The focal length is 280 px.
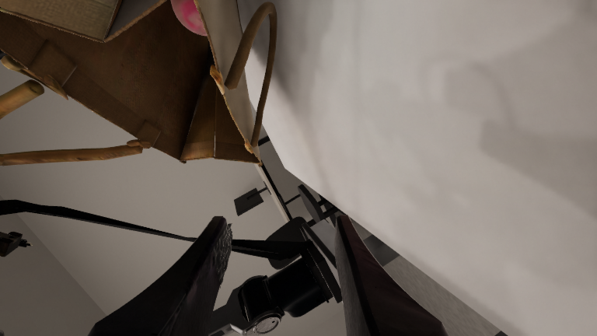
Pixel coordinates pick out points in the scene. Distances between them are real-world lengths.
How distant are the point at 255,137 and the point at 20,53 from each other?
23.7cm

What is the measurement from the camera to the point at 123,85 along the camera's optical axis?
32.7 cm

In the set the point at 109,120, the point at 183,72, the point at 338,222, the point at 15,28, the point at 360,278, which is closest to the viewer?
the point at 360,278

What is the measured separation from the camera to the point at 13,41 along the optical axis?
19.8 centimetres

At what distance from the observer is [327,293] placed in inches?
21.72

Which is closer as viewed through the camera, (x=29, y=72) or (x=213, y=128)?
(x=29, y=72)

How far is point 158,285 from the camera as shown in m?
0.099

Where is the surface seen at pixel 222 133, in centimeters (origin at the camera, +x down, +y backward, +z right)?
(-5.6, -44.7, -12.3)

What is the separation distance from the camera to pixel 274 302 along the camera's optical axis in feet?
1.726

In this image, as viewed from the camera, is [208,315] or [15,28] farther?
[15,28]

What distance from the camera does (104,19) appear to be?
0.589ft

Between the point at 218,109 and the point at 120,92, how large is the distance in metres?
0.146

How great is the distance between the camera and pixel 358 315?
0.308 feet

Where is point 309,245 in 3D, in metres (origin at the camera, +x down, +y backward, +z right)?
(0.162, -0.579, 0.024)

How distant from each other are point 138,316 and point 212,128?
387 mm

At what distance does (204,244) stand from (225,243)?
0.056 ft

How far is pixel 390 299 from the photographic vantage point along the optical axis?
3.59 inches
